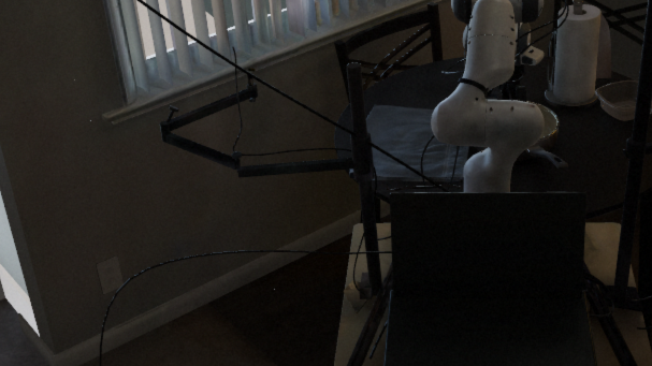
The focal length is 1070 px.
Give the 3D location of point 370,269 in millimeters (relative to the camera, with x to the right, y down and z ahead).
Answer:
(102, 202, 2481)

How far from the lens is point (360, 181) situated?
234.1cm

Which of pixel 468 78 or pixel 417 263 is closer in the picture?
pixel 417 263

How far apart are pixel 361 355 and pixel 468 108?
1.992 feet

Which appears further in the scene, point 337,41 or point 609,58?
point 337,41

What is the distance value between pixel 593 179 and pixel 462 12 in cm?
75.4

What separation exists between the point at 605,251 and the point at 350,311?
2.147 feet

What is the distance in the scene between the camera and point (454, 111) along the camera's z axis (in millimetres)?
2434

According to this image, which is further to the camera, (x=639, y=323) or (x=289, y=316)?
(x=289, y=316)

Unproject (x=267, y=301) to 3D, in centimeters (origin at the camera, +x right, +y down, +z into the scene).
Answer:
(-21.0, 42.7, 385.9)

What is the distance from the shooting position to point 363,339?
2372 millimetres

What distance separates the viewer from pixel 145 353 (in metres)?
3.66

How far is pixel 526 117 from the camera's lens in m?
2.40

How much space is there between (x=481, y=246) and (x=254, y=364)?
4.993 ft

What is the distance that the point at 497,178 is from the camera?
2484 mm

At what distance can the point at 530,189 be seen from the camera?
3.01 metres

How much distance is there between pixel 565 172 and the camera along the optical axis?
3072 mm
